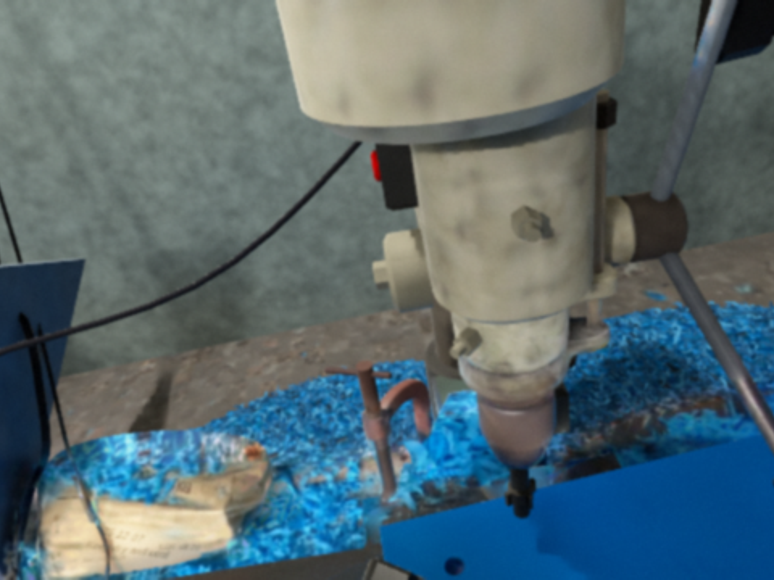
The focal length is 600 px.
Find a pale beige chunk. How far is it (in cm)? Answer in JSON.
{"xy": [179, 505], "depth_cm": 120.5}
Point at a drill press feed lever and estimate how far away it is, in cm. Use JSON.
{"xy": [668, 231], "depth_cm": 43.1}
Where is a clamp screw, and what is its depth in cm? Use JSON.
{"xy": [374, 430], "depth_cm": 62.1}
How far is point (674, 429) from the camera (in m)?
1.320
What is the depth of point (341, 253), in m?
1.827
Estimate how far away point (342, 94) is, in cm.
25.6
